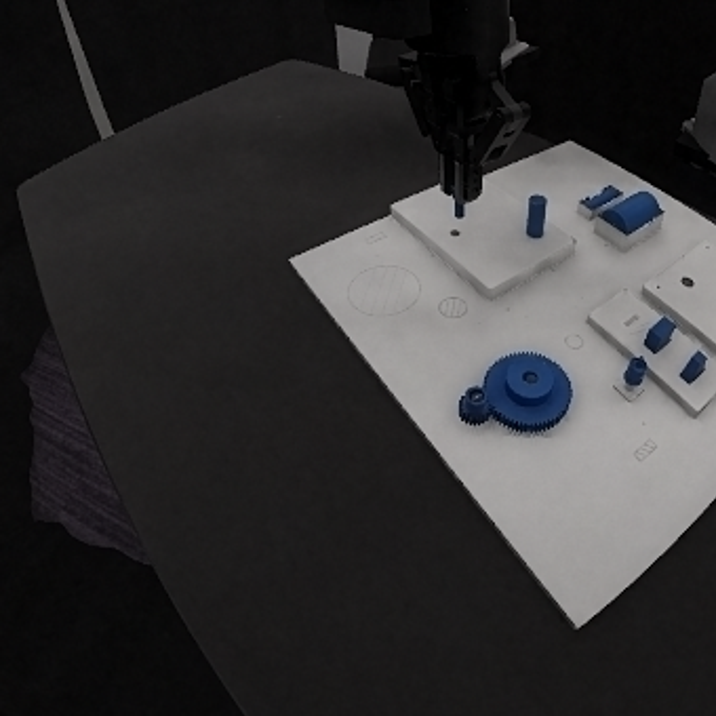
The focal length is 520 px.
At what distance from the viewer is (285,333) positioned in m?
0.42

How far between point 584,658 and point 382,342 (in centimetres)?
26.4

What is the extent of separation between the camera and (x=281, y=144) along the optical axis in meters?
0.65

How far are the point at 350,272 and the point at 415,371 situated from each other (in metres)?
0.12

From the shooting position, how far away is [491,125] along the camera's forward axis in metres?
0.30

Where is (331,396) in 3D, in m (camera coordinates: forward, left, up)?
(0.377, 0.019, -0.028)

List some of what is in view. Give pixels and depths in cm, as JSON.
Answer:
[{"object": "white board", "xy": [594, 302], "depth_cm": 39.3}, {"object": "large blue gear", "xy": [504, 384], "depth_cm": 34.5}]

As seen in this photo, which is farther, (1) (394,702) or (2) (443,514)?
(2) (443,514)

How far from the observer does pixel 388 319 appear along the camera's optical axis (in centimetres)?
41.1

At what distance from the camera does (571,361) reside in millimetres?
361

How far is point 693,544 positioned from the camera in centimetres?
26.5

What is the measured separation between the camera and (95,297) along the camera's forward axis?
48.6cm

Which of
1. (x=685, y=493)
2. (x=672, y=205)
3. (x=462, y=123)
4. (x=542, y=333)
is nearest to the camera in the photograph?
(x=685, y=493)

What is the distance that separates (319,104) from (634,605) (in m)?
0.75

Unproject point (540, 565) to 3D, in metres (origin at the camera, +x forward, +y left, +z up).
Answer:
(0.272, -0.105, -0.122)

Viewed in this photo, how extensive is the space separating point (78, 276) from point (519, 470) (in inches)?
19.15

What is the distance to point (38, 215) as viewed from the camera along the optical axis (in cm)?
63.0

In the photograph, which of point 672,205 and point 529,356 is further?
point 672,205
